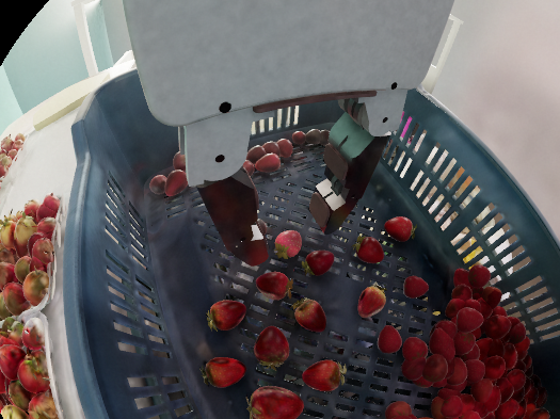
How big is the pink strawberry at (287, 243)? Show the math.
True size ≈ 3.2 cm
Edge pixels: (284, 258), (291, 230)
Size in the image = √((291 − 284)² + (258 − 230)²) = 29 px
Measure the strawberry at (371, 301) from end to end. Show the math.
True size ≈ 3.2 cm
Edge pixels: (370, 316), (373, 285)
Size in the image = √((373 − 370)² + (316 − 285)²) = 31 px
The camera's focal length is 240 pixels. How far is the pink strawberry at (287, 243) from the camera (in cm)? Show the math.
Depth = focal length × true size ÷ size in the image = 240 × 3.2 ÷ 29 = 26.5 cm
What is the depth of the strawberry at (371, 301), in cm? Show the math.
Depth = focal length × true size ÷ size in the image = 240 × 3.2 ÷ 31 = 24.8 cm
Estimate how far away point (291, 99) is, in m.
0.097
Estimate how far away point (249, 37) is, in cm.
6.3
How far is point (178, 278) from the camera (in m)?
0.248
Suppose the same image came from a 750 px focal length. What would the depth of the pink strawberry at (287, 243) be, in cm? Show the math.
Depth = focal length × true size ÷ size in the image = 750 × 3.2 ÷ 29 = 82.8 cm
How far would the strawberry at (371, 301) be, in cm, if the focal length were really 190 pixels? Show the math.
Depth = focal length × true size ÷ size in the image = 190 × 3.2 ÷ 31 = 19.6 cm
